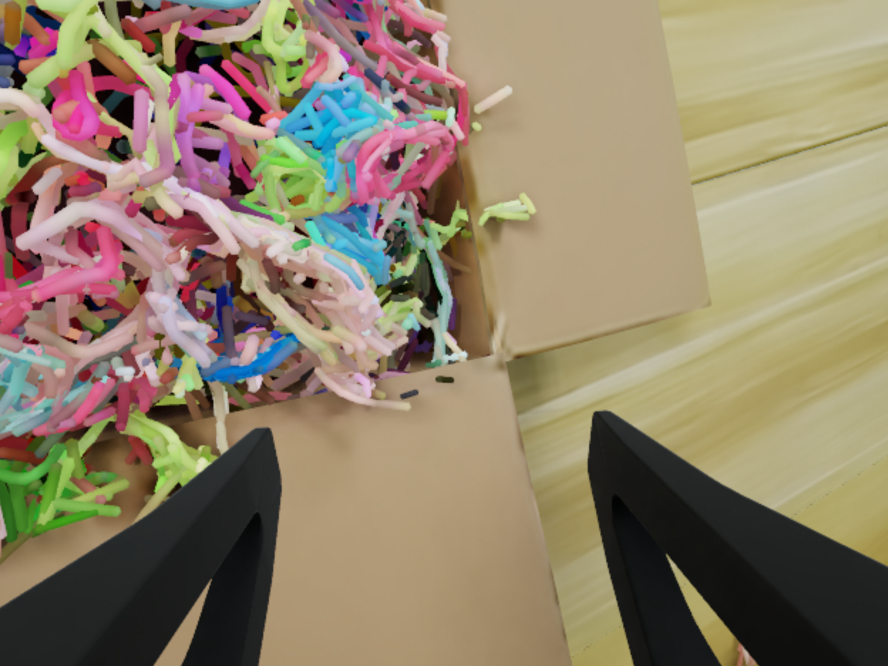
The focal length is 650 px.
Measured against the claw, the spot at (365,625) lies left.
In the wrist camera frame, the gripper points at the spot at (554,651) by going down.
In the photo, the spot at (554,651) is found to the right of the gripper.
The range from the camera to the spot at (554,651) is 0.39 metres.
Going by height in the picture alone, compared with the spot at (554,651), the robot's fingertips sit higher.
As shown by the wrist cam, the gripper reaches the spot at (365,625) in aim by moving down.
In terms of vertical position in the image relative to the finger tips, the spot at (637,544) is further down.
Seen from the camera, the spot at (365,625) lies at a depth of 0.35 metres.
